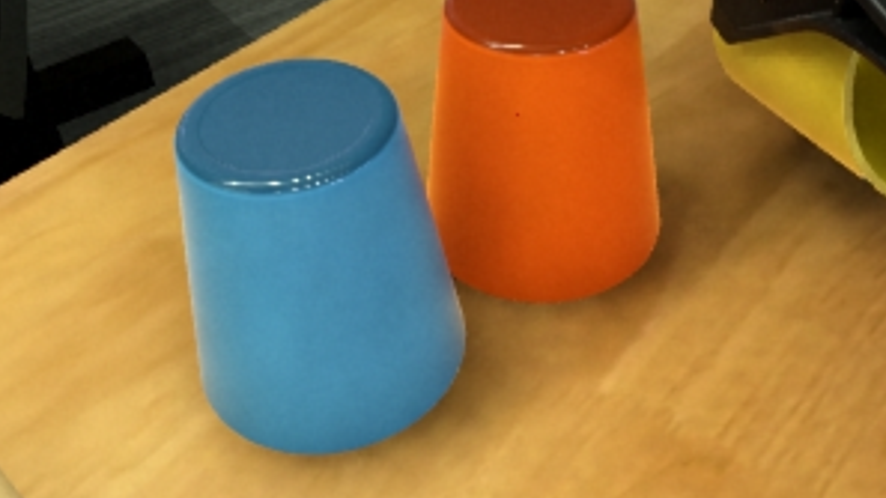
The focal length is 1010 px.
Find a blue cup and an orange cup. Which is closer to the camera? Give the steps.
Blue cup: at (299, 302), depth ≈ 23.9 cm
Orange cup: at (568, 156), depth ≈ 27.8 cm
Depths: 23.9 < 27.8
Closer to the camera: blue cup
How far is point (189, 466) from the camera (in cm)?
26.7
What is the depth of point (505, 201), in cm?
28.7
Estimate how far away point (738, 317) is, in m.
0.30
